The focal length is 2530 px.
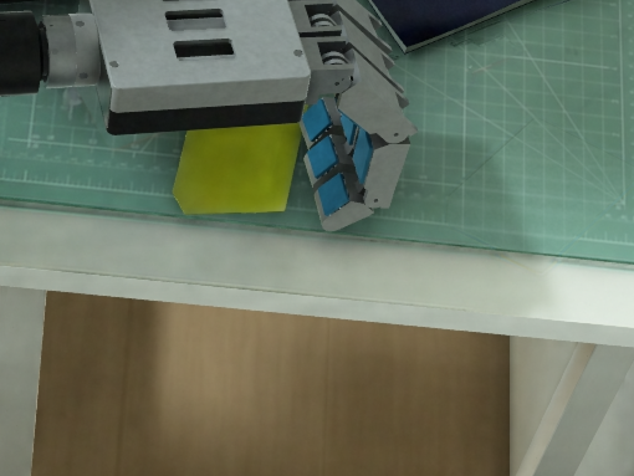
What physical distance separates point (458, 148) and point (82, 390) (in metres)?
0.871

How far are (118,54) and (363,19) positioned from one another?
17.3 centimetres

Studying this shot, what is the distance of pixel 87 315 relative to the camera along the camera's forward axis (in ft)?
7.964

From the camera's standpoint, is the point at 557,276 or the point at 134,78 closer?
the point at 134,78

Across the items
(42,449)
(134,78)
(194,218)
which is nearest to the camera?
(134,78)

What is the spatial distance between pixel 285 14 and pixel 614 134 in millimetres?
279

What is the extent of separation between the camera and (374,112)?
57.29 inches

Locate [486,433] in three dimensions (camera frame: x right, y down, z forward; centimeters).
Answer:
(16.2, 18.7, 242.0)

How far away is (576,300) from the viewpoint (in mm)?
1556

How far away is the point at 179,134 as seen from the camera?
1.575 meters

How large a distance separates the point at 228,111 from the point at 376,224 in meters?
0.178

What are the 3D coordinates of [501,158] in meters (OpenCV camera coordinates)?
(0.117, -0.050, 1.597)

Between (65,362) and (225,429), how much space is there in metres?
0.165

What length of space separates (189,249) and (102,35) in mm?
180

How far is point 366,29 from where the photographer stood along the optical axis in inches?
58.86

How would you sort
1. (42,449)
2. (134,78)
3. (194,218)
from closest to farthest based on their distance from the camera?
(134,78), (194,218), (42,449)

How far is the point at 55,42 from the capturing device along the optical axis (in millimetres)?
1402

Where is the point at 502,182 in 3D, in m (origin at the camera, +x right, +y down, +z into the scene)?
(0.117, -0.035, 1.589)

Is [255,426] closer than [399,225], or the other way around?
[399,225]

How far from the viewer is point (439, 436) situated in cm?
241.1

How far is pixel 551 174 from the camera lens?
1596 mm

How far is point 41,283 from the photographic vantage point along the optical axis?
1533mm

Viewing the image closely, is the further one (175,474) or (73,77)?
(175,474)
